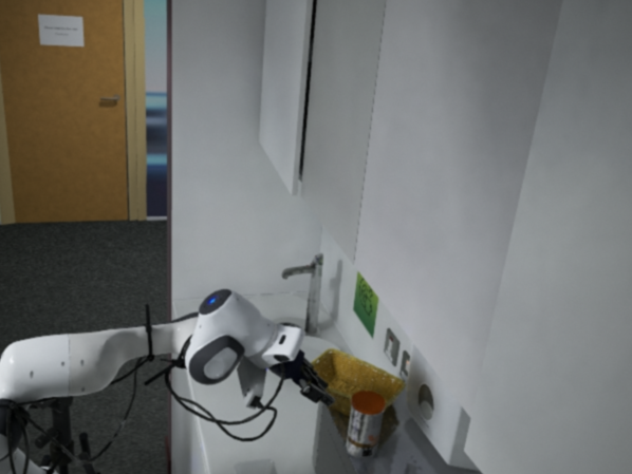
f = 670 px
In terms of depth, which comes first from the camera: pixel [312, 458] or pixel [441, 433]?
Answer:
pixel [441, 433]
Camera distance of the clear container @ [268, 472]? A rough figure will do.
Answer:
around 176 cm
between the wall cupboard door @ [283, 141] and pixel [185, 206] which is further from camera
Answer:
pixel [185, 206]
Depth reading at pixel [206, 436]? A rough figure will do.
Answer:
around 190 cm
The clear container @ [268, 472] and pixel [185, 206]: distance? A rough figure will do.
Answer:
around 108 cm
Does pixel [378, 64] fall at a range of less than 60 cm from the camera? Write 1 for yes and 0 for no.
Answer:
0
